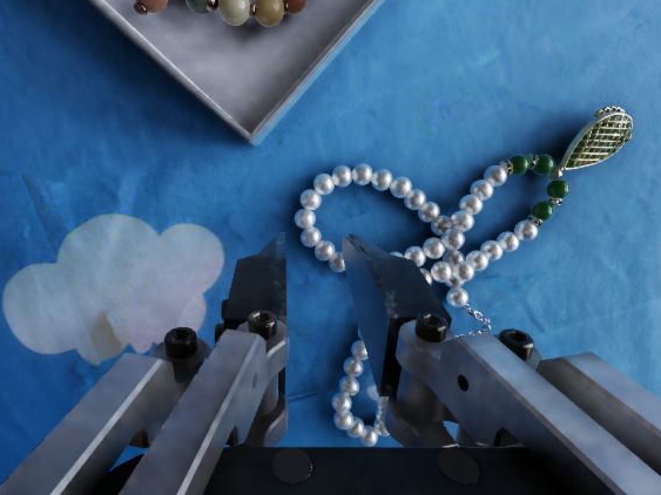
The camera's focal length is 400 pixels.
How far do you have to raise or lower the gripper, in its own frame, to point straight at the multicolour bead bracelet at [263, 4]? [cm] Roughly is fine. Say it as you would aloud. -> Seven centimetres up.
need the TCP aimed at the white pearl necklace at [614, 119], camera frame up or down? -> Up.
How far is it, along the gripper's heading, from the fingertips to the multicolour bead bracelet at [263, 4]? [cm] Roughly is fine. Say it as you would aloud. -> Two centimetres.
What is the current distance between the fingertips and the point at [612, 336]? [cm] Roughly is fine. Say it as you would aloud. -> Fourteen centimetres.
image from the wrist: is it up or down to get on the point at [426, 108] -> Up.
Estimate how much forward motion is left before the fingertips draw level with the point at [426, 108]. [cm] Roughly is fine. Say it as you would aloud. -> Three centimetres.
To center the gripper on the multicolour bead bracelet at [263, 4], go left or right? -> Left.
